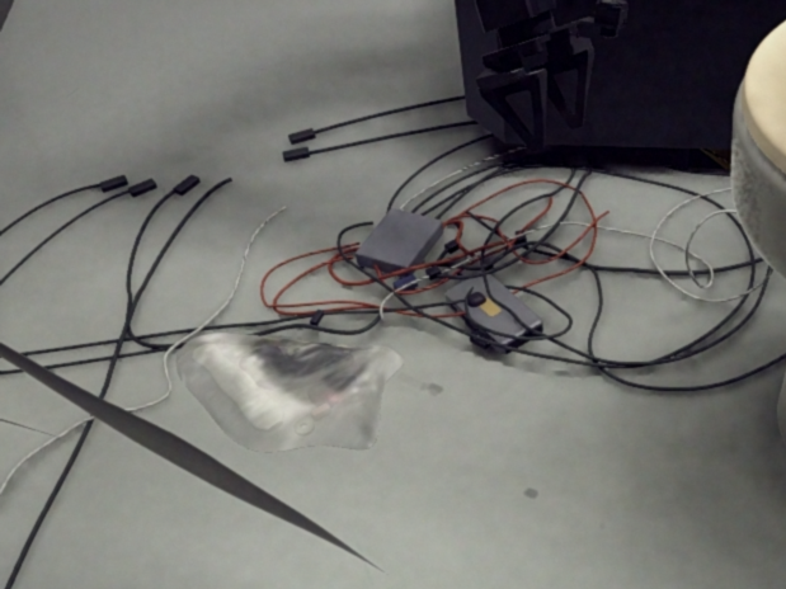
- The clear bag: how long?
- 22.2 cm.
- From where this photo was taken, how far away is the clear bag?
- 118.6 cm.
